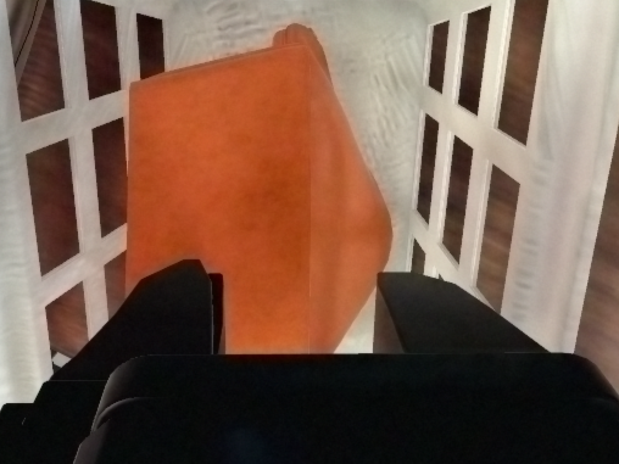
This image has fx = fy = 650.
Between the spot at (418, 149) and the spot at (56, 123), the one that comes first in depth is the spot at (56, 123).
The spot at (321, 49) lies at a distance from the spot at (18, 59) of about 83 millimetres.
The spot at (210, 298) is at a depth of 87 millimetres.
The actual distance between the spot at (518, 61) and the spot at (34, 386) is close to 124 millimetres.
Of the spot at (34, 386) and the spot at (18, 59), the one farther from the camera is the spot at (18, 59).
The actual distance between the spot at (210, 298) and the spot at (418, 149) is close to 83 millimetres.
The spot at (321, 49) appears at a camera distance of 145 millimetres.
As far as I can tell, the spot at (518, 61) is 146 millimetres from the camera.
